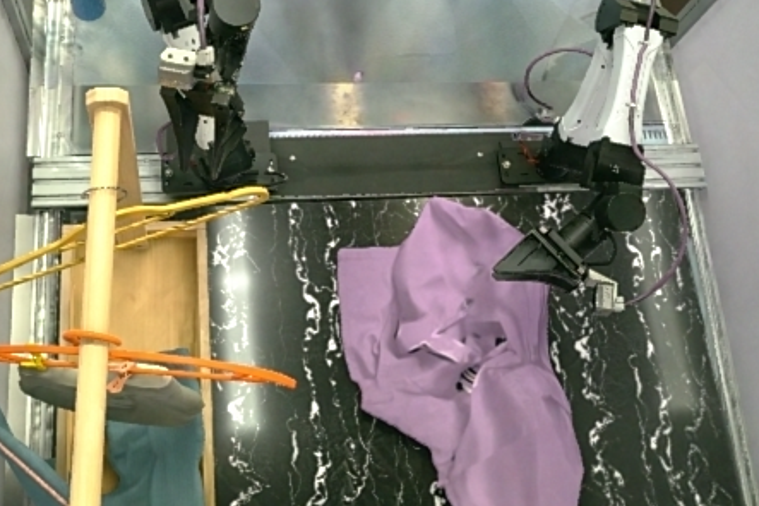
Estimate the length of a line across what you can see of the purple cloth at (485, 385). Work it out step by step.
Real size ≈ 32.7 cm
Edges: (362, 409), (554, 373)
Apparent size = √((554 - 362)² + (409 - 373)²) = 195 px
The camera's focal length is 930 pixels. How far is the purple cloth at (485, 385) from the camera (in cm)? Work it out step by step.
Distance = focal length × real size / apparent size = 930 × 32.7 / 195 = 156.0 cm
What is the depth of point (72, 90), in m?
1.659
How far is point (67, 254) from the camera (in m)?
1.498
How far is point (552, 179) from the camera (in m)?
1.720
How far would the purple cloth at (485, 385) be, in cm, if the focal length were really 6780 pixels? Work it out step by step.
Distance = focal length × real size / apparent size = 6780 × 32.7 / 195 = 1137.0 cm
